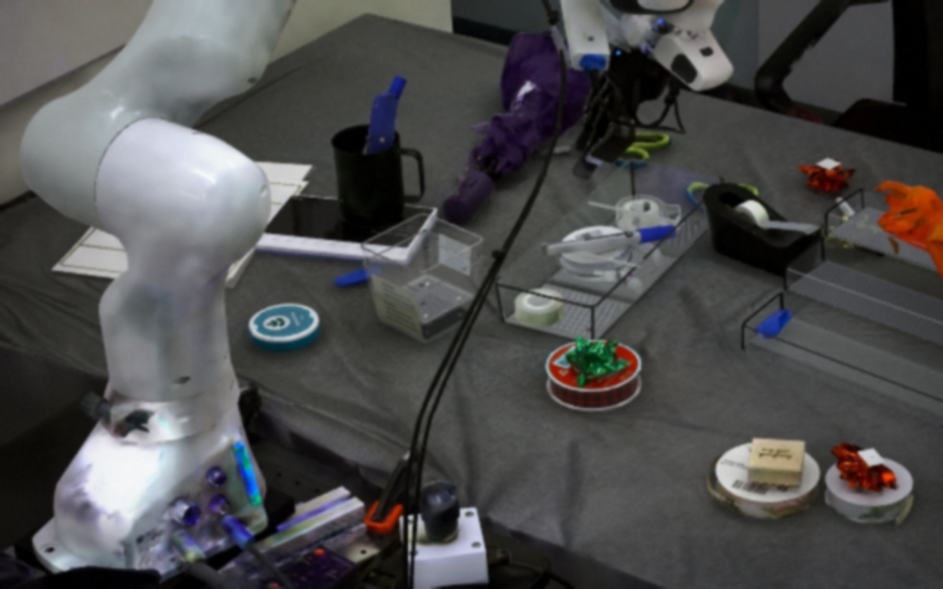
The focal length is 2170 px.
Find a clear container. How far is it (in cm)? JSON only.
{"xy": [438, 248], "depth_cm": 243.3}
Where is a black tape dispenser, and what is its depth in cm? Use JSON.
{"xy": [735, 242], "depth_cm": 248.5}
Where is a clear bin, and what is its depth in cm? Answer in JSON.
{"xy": [433, 320], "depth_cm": 236.6}
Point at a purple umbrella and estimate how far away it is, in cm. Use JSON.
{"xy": [522, 65], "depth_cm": 281.6}
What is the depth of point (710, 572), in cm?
200.6
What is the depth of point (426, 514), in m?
1.959
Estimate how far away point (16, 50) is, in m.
2.685
